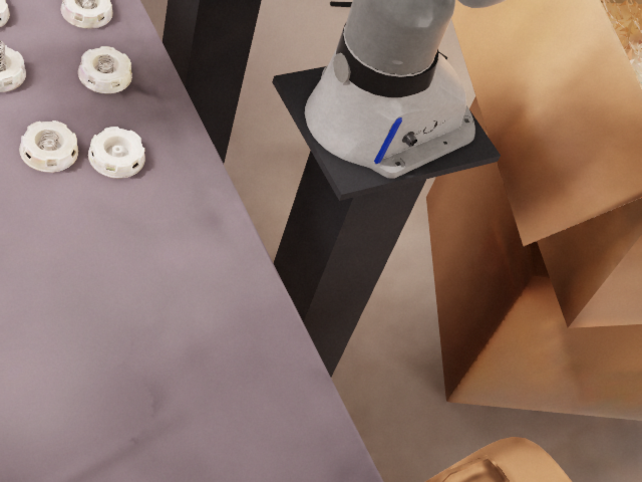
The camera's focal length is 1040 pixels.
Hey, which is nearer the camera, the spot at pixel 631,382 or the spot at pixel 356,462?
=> The spot at pixel 356,462.
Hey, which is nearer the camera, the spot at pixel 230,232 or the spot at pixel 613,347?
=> The spot at pixel 230,232.
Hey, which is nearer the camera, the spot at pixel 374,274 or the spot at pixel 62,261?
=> The spot at pixel 62,261.
